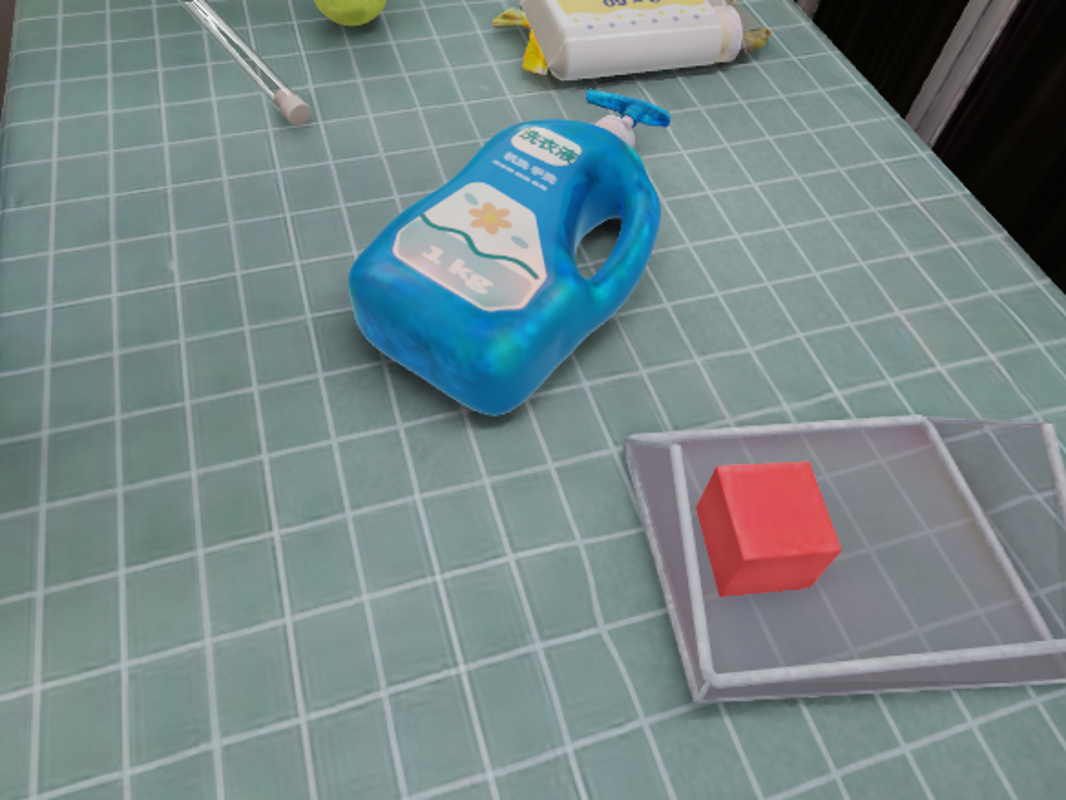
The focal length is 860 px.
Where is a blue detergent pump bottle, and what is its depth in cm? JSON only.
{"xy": [475, 263], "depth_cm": 48.8}
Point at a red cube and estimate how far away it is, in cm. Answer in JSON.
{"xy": [778, 523], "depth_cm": 42.3}
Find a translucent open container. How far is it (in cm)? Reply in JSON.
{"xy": [999, 603], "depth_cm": 45.5}
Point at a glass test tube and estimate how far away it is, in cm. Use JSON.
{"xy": [245, 61], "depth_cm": 68.9}
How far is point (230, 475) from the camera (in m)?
0.47
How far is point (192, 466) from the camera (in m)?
0.48
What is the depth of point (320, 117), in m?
0.68
